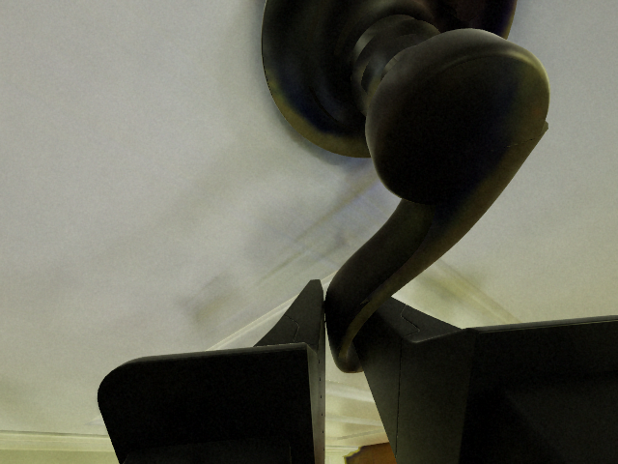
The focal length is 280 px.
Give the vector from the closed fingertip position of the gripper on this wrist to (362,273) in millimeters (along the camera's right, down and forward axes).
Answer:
(6, -13, -42)

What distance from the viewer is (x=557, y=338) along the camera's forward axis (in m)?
0.040

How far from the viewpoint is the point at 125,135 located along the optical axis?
95mm

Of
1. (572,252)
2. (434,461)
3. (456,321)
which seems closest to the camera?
(434,461)

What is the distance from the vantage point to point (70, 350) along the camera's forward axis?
8.94 inches

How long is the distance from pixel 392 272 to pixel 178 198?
0.305ft

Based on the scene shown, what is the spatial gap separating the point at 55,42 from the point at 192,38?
36mm

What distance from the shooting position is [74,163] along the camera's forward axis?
4.01 inches

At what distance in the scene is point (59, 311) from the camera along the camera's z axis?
0.180m

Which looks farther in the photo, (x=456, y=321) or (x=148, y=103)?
(x=456, y=321)

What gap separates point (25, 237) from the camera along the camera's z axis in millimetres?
129

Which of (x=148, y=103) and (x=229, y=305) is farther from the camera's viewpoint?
(x=229, y=305)

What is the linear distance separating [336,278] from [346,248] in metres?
0.063

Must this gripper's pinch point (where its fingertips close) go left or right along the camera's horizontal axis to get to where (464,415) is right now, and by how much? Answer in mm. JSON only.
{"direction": "right", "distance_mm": 16}

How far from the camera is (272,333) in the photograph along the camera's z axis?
0.067 m

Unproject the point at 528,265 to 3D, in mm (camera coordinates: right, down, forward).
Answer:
(130, 20, 166)

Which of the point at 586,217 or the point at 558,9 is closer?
the point at 558,9

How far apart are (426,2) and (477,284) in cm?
16.6

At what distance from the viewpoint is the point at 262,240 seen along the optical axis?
0.138 meters

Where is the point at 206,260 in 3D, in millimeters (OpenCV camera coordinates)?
(-54, 15, 148)

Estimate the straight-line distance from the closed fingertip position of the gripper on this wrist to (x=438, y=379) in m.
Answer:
0.066

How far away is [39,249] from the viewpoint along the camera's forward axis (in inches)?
5.34

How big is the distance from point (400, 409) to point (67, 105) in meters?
0.128

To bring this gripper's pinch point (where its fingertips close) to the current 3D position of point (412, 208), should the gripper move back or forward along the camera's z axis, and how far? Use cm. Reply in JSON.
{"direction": "back", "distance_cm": 5.6}

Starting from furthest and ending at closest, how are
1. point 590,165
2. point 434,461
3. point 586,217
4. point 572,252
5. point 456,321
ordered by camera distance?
1. point 456,321
2. point 572,252
3. point 586,217
4. point 590,165
5. point 434,461

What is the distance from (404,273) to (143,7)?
9.1 cm

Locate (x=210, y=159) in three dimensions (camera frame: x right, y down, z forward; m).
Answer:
(-0.037, -0.027, 0.103)
